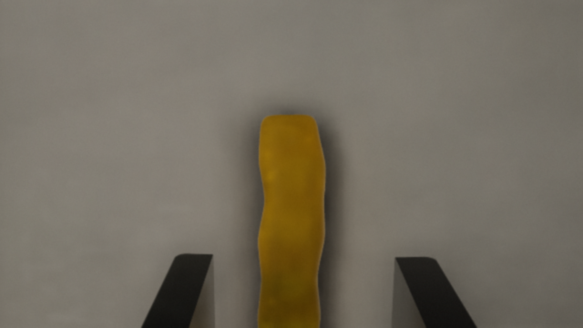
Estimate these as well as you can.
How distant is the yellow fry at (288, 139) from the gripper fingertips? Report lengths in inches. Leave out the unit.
1.4
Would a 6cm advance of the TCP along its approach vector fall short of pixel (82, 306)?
no
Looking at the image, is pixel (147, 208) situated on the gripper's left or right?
left
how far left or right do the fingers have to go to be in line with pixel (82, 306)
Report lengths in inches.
left 2.0
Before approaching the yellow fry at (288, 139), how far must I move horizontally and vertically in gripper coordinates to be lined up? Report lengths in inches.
left 0.1, up 1.0
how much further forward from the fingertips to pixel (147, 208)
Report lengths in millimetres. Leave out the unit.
31
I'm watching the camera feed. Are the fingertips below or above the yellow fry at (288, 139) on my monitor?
below
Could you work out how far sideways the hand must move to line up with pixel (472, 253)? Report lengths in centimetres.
right 3.9
